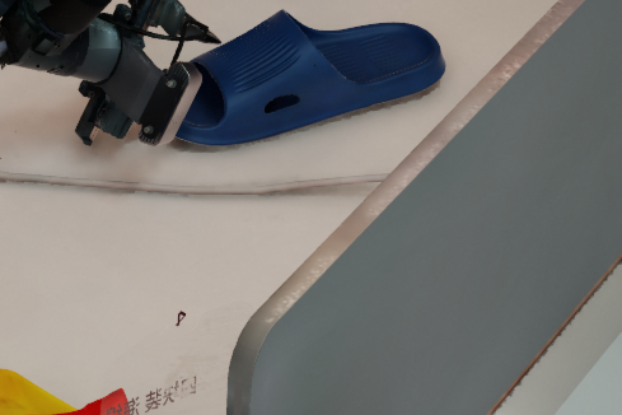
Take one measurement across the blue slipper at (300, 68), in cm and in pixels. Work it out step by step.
True span ≈ 10.7 cm
Edges: (283, 9), (317, 123)
Apparent span = √((317 − 283)² + (123 − 9)²) = 119 px
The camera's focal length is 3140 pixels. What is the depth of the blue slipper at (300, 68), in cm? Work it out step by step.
Distance from the camera = focal length × true span ÷ apparent span = 3140 × 10.7 ÷ 119 = 282.3 cm
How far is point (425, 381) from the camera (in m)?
2.30
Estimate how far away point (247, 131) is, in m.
2.77
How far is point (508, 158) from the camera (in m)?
2.31
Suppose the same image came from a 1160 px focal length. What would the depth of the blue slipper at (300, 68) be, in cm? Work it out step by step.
Distance from the camera = focal length × true span ÷ apparent span = 1160 × 10.7 ÷ 119 = 104.3 cm
